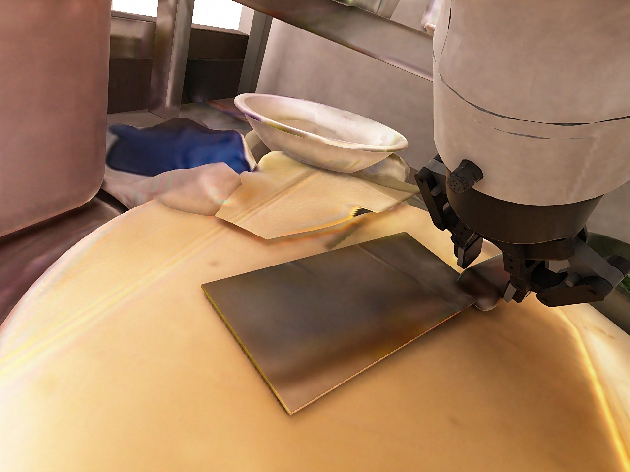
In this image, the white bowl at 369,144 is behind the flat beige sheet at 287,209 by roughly 17 cm.
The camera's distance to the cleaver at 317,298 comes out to 25 cm.
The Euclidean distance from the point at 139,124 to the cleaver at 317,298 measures 42 cm.
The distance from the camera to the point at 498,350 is 28 cm.
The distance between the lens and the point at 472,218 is 20 cm.
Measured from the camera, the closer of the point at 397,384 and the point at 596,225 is the point at 397,384.
